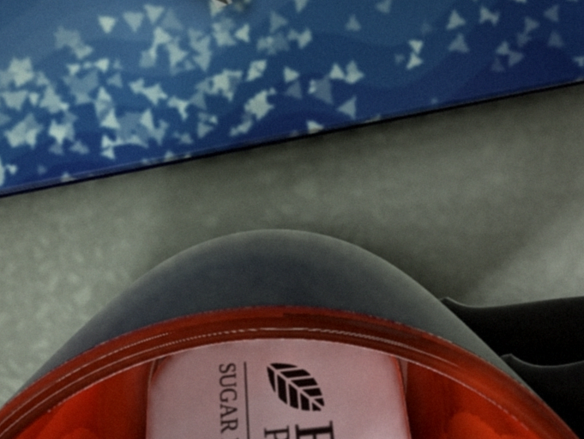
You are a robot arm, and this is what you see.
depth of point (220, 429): 136 mm
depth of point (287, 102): 131 mm
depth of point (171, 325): 77 mm
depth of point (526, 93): 153 mm
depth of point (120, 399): 156 mm
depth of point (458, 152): 157 mm
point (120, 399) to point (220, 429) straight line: 31 mm
